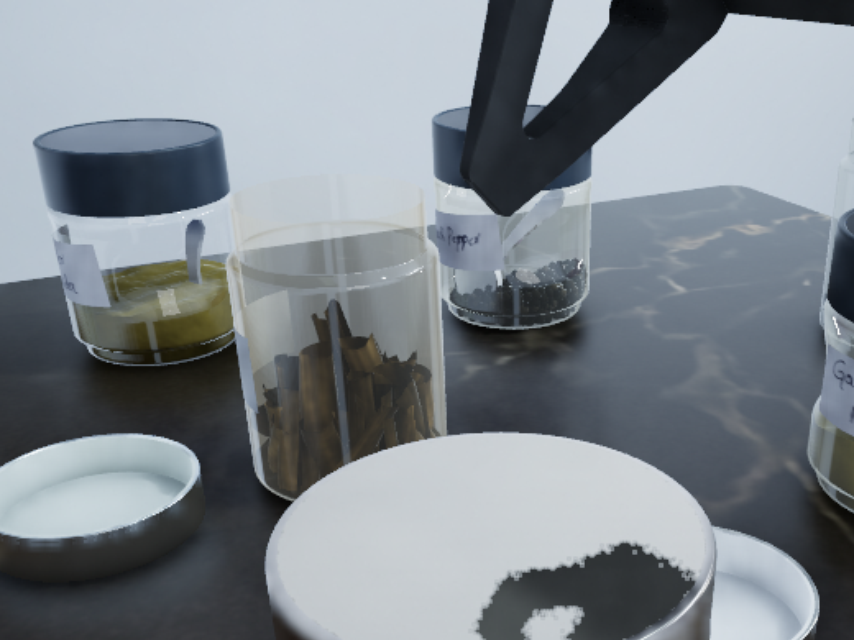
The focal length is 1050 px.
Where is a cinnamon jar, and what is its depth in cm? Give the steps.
Position in the image: (306, 273)
Edge pixels: (236, 346), (441, 318)
Size in the image = sqrt((441 - 236)^2 + (346 - 318)^2) = 207 px
Actual size: about 7.7 cm
Distance from the camera = focal length * actual size / size in the image = 1050 * 7.7 / 207 = 39.1 cm
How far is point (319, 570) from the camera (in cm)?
17.1
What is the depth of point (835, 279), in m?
0.387
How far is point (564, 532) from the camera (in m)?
0.182
